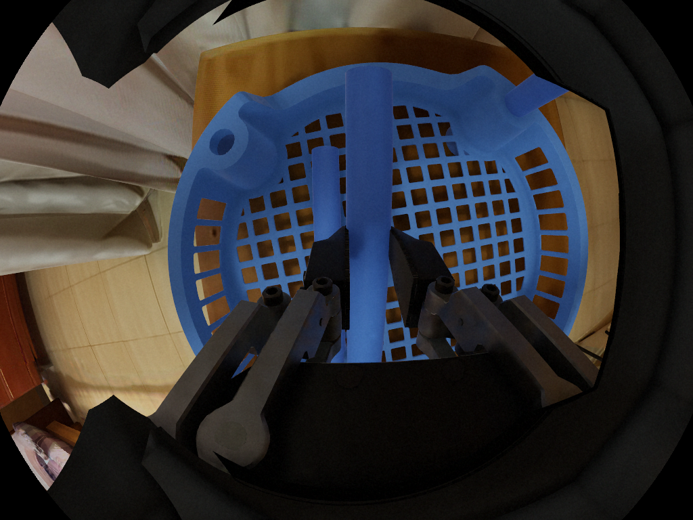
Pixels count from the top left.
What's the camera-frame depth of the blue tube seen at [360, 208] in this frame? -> 4.3 in, roughly.
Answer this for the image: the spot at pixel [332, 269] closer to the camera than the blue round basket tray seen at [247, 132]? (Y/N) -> Y.
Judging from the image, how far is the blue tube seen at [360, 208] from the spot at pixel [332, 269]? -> About 1.6 in apart.
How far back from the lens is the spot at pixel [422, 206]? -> I'd say 8.2 in.
